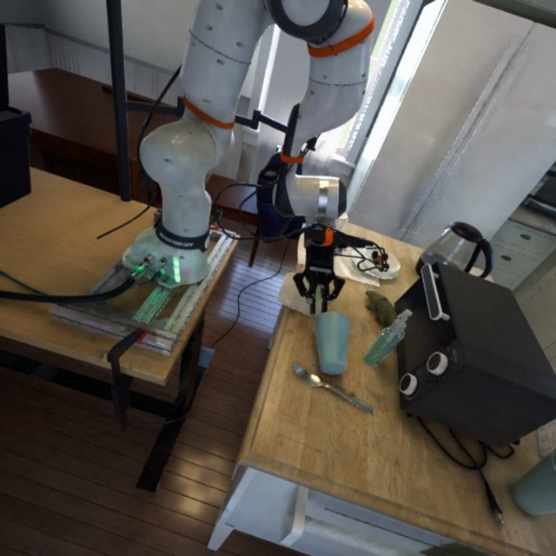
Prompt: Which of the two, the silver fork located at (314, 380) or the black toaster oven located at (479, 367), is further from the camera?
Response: The silver fork is more distant.

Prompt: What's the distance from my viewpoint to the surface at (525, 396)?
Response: Roughly 22.1 in.

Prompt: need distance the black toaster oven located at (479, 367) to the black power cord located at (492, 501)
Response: Straight line: 10.0 in.

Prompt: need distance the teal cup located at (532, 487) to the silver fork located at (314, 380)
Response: My estimate is 17.2 in.

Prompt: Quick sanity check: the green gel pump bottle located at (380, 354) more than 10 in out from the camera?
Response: yes

